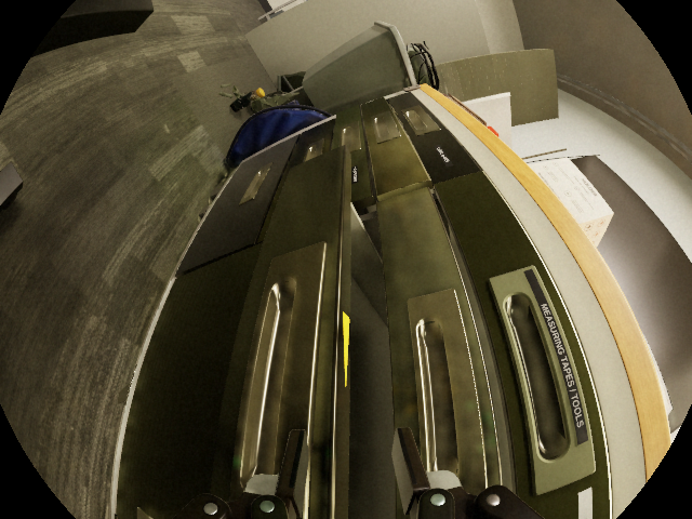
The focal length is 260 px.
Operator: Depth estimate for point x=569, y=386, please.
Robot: ~13.0 cm
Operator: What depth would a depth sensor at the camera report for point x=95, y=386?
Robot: ~36.6 cm
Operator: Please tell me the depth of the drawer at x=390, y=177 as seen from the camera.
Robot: ~39.7 cm
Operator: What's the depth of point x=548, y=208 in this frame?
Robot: ~24.4 cm
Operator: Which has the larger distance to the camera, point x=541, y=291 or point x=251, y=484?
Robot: point x=541, y=291
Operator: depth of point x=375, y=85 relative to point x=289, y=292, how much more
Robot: ~65.4 cm
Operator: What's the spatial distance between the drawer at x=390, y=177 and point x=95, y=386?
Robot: ~82.5 cm
